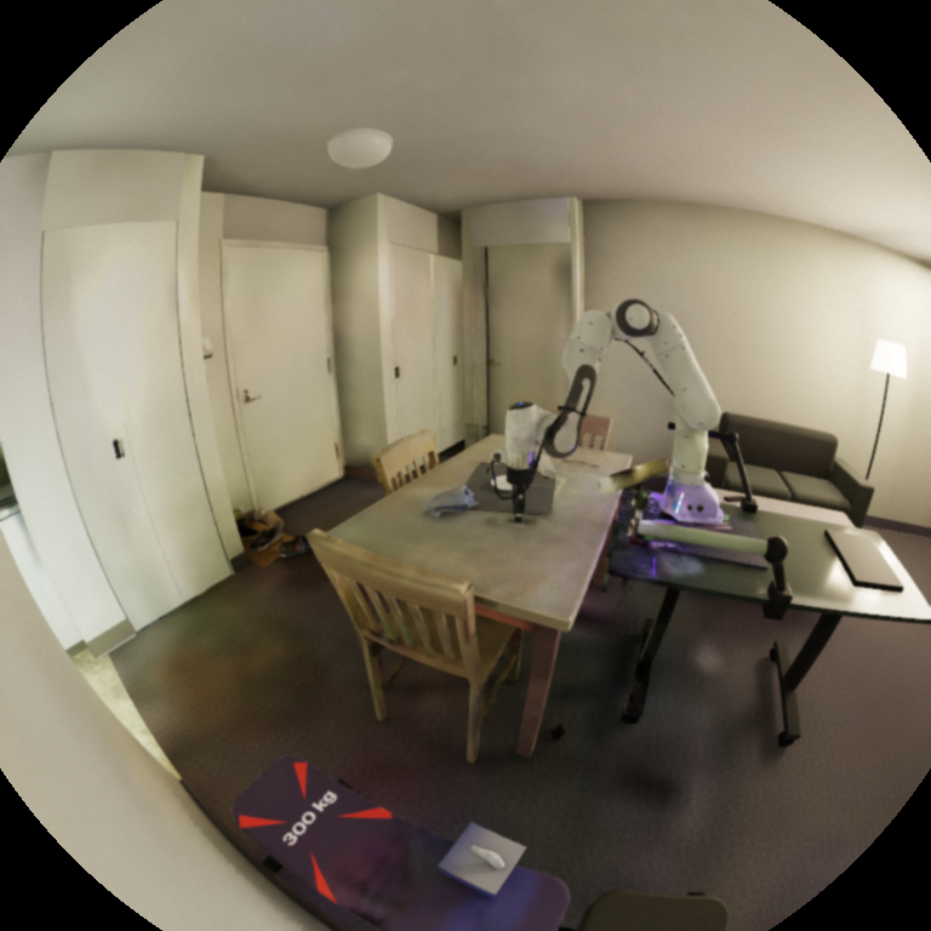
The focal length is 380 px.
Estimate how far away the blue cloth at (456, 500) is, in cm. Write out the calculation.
Real size ~ 17.2 cm
Opposite edges: (427, 511), (473, 494)
Size in pixels = sqrt((473 - 427)**2 + (511 - 494)**2) = 49 px
Distance from the camera = focal length * real size / size in pixels = 380 * 17.2 / 49 = 133.4 cm
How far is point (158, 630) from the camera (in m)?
1.472
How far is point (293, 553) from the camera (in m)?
2.265
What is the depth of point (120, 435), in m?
1.309
